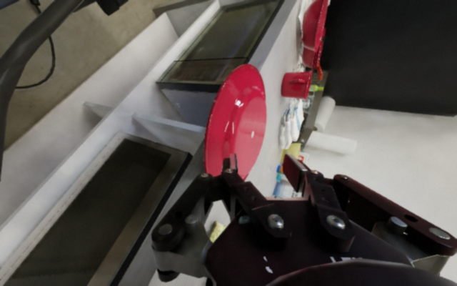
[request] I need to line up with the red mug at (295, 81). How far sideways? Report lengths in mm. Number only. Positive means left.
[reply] -168
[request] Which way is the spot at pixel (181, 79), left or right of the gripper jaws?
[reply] left
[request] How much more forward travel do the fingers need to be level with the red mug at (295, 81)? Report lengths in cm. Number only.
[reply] 35.5
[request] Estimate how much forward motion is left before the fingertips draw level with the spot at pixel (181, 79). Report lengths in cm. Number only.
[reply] 39.0
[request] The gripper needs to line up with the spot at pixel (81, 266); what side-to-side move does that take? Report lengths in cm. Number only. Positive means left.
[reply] 29.9
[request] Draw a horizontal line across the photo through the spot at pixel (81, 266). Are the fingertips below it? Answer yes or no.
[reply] No.
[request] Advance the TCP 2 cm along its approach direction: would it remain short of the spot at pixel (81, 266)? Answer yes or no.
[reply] Yes.
